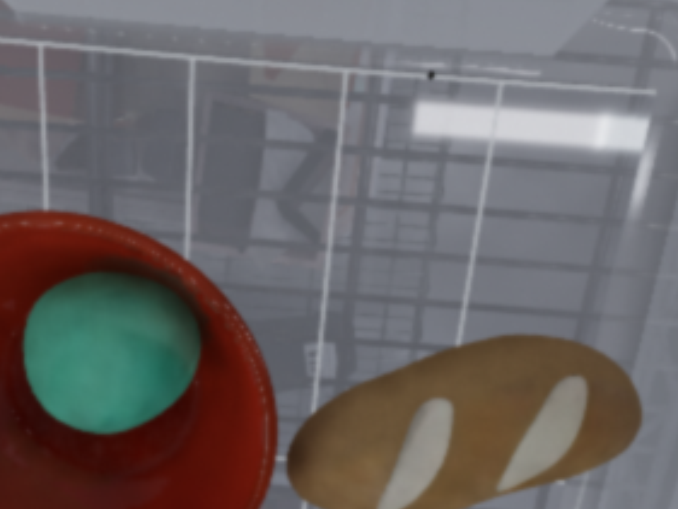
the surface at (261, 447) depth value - 9.4 inches
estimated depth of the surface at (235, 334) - 9.1 inches
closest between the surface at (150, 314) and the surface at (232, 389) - The surface at (150, 314)
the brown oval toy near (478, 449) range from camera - 9.6 inches
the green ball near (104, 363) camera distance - 8.6 inches
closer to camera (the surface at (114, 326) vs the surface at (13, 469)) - The surface at (114, 326)
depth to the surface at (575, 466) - 9.9 inches
